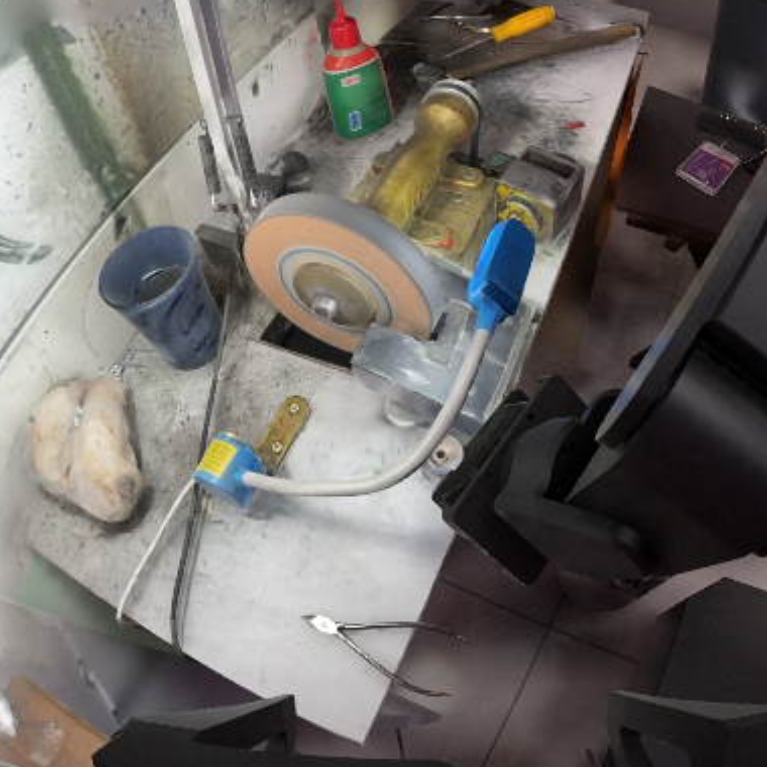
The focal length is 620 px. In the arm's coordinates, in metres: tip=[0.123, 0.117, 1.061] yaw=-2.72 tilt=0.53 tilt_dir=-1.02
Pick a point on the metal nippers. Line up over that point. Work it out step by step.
Metal nippers: at (327, 622)
Going straight down, the gripper lands at: (473, 714)
Offset right in the picture ~ -0.087 m
Offset up in the picture ~ 0.059 m
Picture right, in the arm's axes = (cos(yaw), sin(yaw)) = (cos(-2.72), sin(-2.72)) = (-0.912, -0.409)
Picture up, in the arm's axes = (-sin(yaw), cos(yaw)) = (0.409, -0.912)
Move = offset right * picture right + offset up * picture up = -0.087 * (-0.912, -0.409) + 0.059 * (0.409, -0.912) = (0.103, -0.018) m
New position = tip + move = (0.123, 0.117) + (0.103, -0.018) = (0.226, 0.099) m
Distance to move = sqrt(0.103**2 + (-0.018)**2) = 0.105 m
Already lined up (within 0.02 m)? 0.105 >= 0.02, so no
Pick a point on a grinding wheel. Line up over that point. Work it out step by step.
Grinding wheel: at (330, 281)
Going straight down, the gripper lands at: (473, 714)
Offset right in the picture ~ -0.080 m
Offset up in the picture ~ 0.263 m
Picture right, in the arm's axes = (cos(yaw), sin(yaw)) = (cos(-2.72), sin(-2.72)) = (-0.912, -0.409)
Picture up, in the arm's axes = (-sin(yaw), cos(yaw)) = (0.409, -0.912)
Move = offset right * picture right + offset up * picture up = -0.080 * (-0.912, -0.409) + 0.263 * (0.409, -0.912) = (0.181, -0.207) m
New position = tip + move = (0.123, 0.117) + (0.181, -0.207) = (0.304, -0.090) m
Distance to move = sqrt(0.181**2 + (-0.207)**2) = 0.275 m
Already lined up (within 0.02 m)? 0.275 >= 0.02, so no
